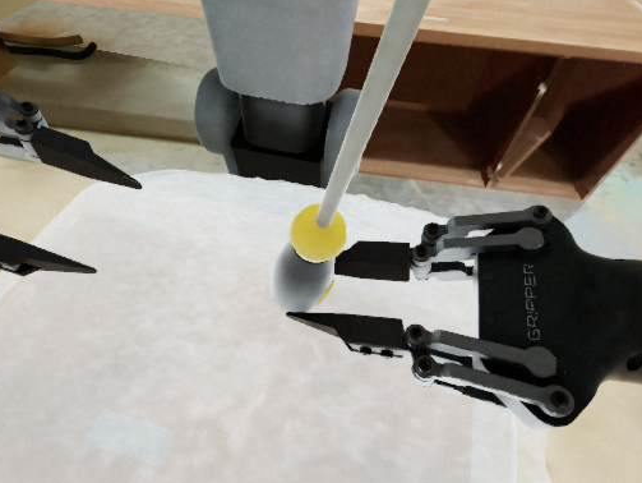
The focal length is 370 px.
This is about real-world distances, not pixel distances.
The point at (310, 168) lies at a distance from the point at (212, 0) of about 0.261 meters.
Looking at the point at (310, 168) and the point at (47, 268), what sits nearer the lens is the point at (47, 268).
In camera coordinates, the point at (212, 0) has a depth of 0.417 meters.
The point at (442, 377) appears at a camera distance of 0.144 meters.
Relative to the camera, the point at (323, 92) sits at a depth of 0.494 meters.
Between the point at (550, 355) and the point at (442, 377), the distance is 0.039 meters.
